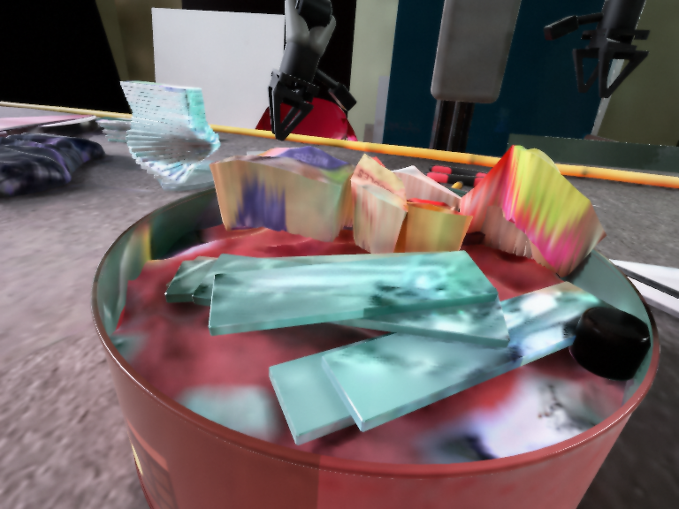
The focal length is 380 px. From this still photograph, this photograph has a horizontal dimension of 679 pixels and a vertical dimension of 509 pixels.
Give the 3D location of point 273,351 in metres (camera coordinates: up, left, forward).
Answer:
(-0.038, 0.026, 0.149)

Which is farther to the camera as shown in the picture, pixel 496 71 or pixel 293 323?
pixel 496 71

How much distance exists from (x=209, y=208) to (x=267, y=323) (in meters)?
0.137

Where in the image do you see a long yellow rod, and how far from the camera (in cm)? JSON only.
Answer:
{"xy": [311, 140], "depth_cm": 76.7}

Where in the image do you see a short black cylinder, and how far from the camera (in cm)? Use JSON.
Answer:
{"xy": [612, 353], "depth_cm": 13.7}

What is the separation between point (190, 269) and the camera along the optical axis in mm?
178

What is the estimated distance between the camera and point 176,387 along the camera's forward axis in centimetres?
13.0

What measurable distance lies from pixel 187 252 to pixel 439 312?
5.72 inches

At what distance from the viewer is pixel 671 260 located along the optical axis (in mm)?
389

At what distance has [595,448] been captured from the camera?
0.102 metres

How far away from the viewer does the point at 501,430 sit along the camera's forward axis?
13.0 centimetres

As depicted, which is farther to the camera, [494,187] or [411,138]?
[411,138]

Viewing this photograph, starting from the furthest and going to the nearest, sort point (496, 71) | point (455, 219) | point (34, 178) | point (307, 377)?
point (496, 71) → point (34, 178) → point (455, 219) → point (307, 377)

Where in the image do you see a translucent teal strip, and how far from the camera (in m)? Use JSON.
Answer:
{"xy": [364, 388], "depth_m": 0.120}

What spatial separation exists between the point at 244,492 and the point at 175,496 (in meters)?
0.038

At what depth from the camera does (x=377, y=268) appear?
162mm

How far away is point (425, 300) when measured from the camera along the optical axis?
0.146m

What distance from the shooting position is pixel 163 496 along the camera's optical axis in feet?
0.422

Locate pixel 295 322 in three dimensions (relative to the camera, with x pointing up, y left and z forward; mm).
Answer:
(-25, 16, 138)

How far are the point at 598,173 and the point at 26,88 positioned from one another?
6.664ft
